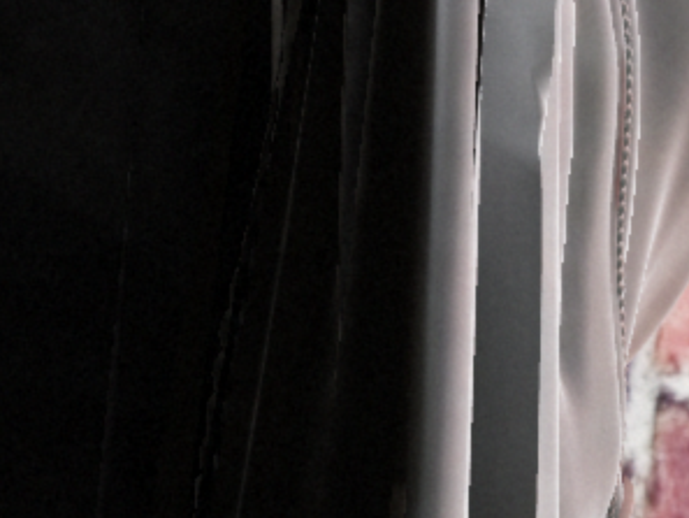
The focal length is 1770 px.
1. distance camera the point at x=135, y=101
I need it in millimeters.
Roughly 117 millimeters from the viewpoint.
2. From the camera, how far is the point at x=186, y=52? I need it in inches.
The camera is 4.6 inches from the point at x=186, y=52.
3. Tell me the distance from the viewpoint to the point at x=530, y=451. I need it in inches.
I'd say 4.2 inches.
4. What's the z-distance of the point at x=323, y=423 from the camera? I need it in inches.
That's 3.8 inches.
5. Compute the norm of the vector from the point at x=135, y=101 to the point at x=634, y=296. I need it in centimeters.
Around 27.4 centimeters.
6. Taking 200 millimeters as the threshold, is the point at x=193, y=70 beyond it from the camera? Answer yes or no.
No
